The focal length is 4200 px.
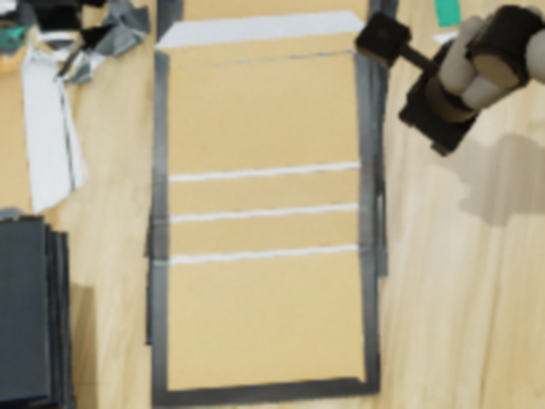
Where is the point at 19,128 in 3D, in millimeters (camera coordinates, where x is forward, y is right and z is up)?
(4363, -263, 79)

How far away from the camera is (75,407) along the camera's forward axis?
4084 millimetres

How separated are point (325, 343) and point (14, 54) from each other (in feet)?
1.69

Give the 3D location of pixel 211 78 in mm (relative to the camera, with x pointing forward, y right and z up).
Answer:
(4362, -64, 131)

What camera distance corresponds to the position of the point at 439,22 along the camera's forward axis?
4.39 metres

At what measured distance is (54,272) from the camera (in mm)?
4095

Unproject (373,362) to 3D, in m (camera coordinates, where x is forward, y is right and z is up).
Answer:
(4.109, 0.099, -0.155)

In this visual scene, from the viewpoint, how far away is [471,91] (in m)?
4.04

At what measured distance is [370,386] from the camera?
4092mm

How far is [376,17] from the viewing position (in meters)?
4.09

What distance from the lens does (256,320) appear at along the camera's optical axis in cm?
415.7

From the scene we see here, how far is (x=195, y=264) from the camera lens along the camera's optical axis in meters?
4.21

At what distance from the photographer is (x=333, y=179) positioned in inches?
167.46
